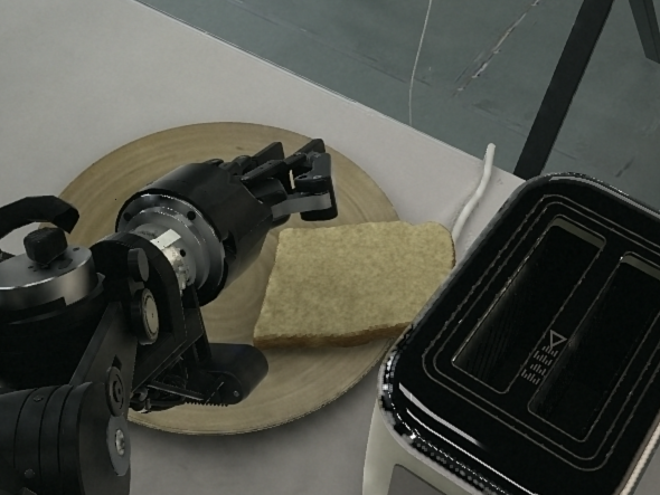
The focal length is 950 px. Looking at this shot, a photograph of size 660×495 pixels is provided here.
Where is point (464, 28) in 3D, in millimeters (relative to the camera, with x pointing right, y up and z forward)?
(298, 485, 2099)

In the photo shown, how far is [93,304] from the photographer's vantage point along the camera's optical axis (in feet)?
1.44

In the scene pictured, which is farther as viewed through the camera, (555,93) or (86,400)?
(555,93)

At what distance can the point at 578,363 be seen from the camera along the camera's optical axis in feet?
2.32

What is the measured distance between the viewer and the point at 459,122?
1925 millimetres

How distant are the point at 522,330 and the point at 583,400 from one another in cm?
6.8

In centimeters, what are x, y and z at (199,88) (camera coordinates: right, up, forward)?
(-12.5, 15.2, 91.6)

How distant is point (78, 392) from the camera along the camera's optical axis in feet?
1.22

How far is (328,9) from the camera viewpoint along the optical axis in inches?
83.38

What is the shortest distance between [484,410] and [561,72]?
0.84 m

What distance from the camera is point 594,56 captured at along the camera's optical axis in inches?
81.17

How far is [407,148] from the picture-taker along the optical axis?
88.0 centimetres

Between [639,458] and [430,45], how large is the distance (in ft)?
5.39

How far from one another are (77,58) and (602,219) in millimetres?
556

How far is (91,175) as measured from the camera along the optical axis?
0.81 meters

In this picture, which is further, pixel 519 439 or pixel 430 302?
pixel 430 302

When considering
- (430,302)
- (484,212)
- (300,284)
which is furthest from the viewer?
(484,212)
